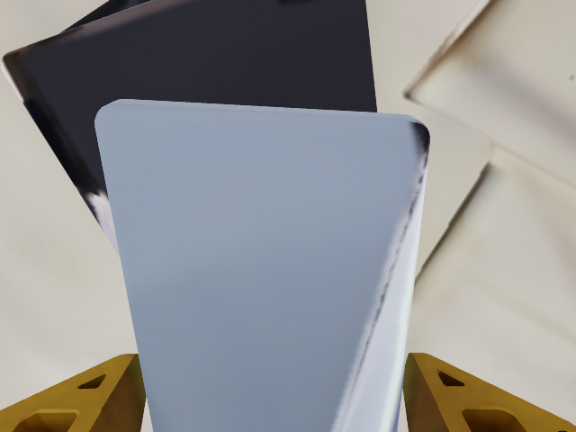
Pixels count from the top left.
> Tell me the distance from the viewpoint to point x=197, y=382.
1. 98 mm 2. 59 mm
1
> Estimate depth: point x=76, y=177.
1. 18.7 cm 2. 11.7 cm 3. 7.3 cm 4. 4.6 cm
2
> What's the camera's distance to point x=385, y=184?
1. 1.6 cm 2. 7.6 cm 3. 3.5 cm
2
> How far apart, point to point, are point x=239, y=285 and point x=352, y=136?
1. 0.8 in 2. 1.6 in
2
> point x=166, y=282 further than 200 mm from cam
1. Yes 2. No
2
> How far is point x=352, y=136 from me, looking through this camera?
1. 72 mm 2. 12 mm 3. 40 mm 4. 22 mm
1
